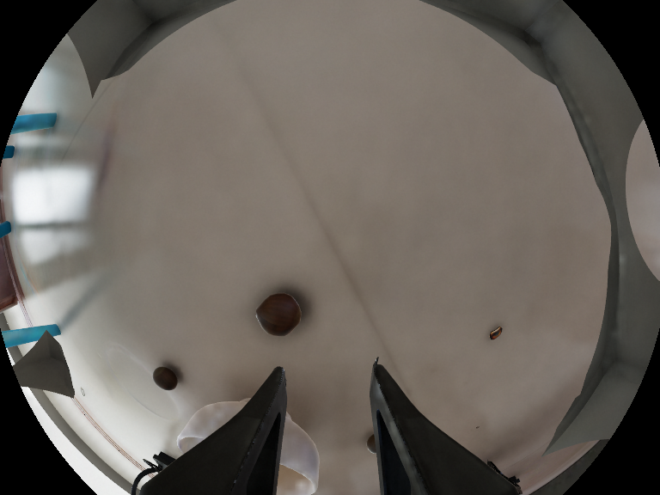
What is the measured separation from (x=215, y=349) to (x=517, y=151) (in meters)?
0.27

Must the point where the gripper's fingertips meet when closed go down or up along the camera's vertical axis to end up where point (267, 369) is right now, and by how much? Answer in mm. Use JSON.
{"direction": "down", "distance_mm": 38}

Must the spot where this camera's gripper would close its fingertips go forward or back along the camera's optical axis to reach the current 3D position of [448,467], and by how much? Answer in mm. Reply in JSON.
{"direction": "back", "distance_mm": 60}

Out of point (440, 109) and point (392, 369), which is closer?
point (440, 109)

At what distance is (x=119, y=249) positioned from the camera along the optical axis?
0.476ft

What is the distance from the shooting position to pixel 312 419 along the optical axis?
0.558 feet

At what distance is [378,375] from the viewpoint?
0.259ft

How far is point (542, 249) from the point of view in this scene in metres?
0.12

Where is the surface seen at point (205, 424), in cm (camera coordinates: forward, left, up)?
(10.7, 8.2, -11.7)

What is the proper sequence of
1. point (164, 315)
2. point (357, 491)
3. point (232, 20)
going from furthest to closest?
point (357, 491) → point (164, 315) → point (232, 20)

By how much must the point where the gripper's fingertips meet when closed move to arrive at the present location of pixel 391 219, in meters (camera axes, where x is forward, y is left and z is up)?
(0.038, -0.035, 0.071)

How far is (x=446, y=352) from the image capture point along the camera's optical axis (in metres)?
0.15

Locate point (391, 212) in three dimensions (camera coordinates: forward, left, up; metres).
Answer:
(0.128, -0.035, 0.020)

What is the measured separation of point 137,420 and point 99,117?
44.1 centimetres

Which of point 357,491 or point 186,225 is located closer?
point 186,225

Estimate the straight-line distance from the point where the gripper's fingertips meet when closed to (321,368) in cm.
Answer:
7.2

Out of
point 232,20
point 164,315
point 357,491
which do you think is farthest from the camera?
point 357,491

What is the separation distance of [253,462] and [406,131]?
0.16 metres

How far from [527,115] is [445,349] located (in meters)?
0.18

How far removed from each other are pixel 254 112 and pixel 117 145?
134mm

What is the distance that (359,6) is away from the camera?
96mm

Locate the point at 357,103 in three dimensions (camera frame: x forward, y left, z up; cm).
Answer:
(11.5, -1.5, 8.2)

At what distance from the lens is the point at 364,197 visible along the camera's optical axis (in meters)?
0.13

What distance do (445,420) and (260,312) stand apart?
20.7cm

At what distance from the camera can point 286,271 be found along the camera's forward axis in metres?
0.14

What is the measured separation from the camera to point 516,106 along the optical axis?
0.343 feet

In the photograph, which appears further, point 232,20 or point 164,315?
point 164,315
